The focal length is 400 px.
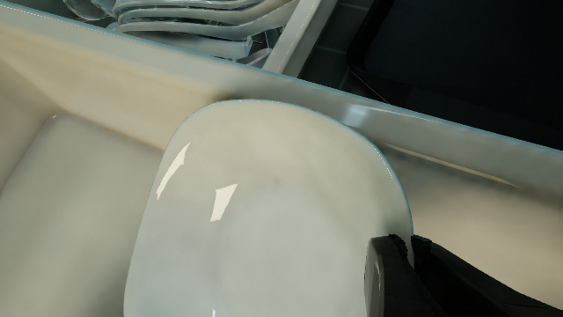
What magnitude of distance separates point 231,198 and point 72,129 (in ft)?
0.932

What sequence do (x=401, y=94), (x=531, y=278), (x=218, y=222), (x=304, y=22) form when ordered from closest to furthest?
(x=218, y=222)
(x=531, y=278)
(x=304, y=22)
(x=401, y=94)

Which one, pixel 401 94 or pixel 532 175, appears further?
pixel 401 94

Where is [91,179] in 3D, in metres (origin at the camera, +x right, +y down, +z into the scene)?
(-0.175, 0.019, 0.370)

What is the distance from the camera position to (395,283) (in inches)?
3.53

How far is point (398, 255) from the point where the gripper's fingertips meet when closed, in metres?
0.020

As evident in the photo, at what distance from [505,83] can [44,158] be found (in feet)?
1.369

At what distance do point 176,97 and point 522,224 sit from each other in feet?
0.582

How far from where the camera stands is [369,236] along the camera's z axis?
136 millimetres

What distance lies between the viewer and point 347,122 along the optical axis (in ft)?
0.558

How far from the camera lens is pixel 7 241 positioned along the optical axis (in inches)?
14.50

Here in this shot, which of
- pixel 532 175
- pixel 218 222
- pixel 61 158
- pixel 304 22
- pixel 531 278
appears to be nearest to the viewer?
pixel 532 175

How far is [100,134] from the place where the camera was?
1.269 ft

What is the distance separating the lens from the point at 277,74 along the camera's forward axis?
0.623 feet

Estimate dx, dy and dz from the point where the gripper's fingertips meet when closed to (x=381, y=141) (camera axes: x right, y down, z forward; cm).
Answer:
(0.6, -3.8, 4.1)

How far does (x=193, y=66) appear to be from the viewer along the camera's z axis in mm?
202

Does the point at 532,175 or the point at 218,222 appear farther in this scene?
the point at 218,222

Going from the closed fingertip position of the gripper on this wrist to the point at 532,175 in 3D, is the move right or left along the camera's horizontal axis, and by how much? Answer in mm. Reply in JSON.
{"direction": "right", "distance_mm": 56}

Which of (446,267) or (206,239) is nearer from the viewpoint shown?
(446,267)

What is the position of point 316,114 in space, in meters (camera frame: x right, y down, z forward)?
(0.012, -0.015, 0.140)

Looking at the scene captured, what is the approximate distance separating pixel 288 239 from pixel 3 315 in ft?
1.020

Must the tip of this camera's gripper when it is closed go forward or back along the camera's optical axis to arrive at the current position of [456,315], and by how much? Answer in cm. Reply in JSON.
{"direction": "back", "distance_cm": 2.7}

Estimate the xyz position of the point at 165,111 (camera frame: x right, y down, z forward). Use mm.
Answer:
(-72, -29, 250)

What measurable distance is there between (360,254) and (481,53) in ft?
0.816

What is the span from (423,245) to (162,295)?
126 mm

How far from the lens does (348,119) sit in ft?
0.559

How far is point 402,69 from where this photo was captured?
33.3cm
